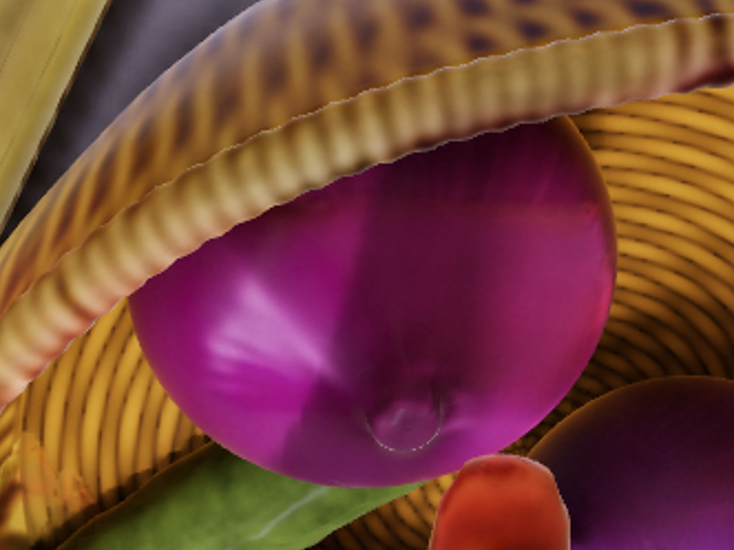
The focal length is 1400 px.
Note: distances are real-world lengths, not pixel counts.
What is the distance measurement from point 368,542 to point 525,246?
0.374 ft

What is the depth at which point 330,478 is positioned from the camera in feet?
0.694

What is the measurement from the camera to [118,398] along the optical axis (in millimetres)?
258

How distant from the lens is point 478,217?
0.187 metres

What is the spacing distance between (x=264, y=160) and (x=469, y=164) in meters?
0.042

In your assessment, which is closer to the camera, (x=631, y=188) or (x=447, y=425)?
(x=447, y=425)

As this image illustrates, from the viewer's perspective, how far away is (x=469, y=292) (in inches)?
7.41

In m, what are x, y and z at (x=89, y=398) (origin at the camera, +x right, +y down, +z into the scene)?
(-0.050, 0.022, 0.257)

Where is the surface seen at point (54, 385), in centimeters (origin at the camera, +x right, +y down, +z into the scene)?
(-5.6, 2.0, 25.4)

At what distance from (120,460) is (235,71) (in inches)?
4.32

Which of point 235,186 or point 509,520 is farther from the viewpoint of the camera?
point 235,186

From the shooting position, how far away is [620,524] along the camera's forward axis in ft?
0.737

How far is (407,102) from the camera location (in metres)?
0.151

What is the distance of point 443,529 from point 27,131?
128mm

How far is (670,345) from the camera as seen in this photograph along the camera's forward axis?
26.5cm

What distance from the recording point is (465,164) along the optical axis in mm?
187

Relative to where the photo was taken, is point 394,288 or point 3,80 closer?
point 394,288
